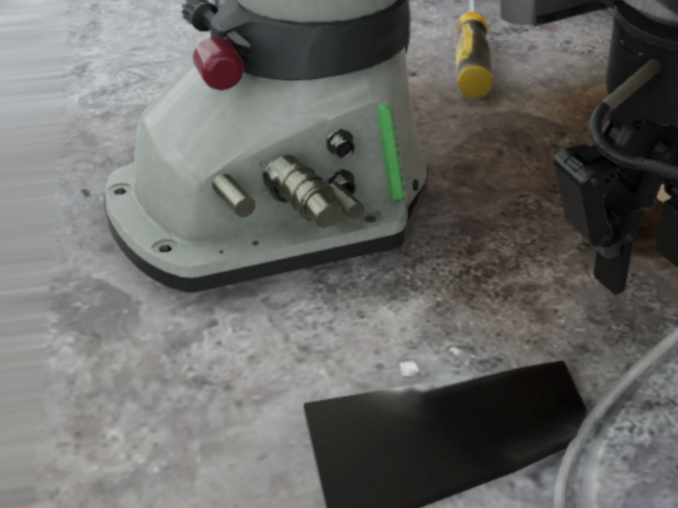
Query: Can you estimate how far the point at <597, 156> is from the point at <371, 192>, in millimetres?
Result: 206 mm.
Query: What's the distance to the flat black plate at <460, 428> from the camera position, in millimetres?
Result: 675 mm.
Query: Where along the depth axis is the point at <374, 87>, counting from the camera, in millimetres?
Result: 776 mm.
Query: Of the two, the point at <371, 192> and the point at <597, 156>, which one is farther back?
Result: The point at <371, 192>.
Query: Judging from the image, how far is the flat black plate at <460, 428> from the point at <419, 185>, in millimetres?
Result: 223 mm.
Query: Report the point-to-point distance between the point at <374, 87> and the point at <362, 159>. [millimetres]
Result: 49 mm.
